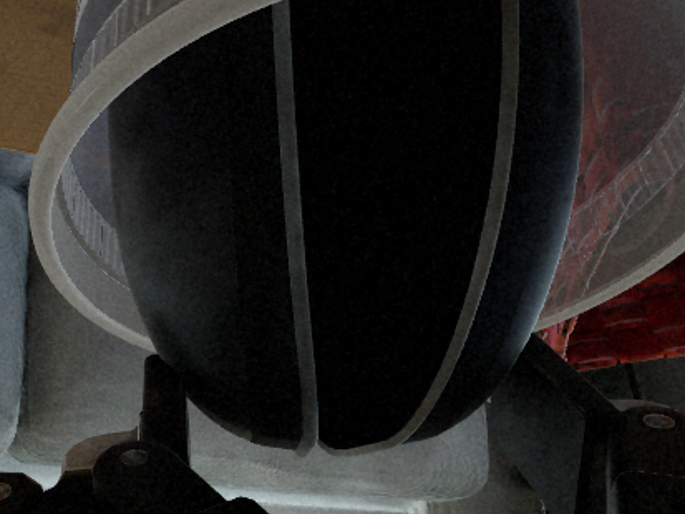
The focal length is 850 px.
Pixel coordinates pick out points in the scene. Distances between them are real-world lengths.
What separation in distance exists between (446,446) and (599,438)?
141.6 centimetres

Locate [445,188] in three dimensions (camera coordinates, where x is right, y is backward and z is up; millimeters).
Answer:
(21, -192, 14)

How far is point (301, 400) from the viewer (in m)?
0.142

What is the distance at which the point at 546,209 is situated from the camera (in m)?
0.146

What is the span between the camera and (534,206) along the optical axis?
0.144 m

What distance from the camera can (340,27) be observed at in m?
0.191

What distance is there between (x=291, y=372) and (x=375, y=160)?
6.0 cm

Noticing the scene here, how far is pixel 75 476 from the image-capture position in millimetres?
118

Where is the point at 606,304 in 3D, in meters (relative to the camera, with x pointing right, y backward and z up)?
(0.106, -0.366, -0.021)

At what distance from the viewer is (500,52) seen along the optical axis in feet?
0.465

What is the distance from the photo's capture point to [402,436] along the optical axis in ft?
0.497

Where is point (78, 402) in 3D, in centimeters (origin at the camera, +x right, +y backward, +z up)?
(-36.3, -112.5, -20.0)

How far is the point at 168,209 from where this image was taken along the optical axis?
0.448 feet

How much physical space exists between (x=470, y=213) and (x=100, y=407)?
1045 mm

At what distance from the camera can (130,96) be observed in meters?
0.142
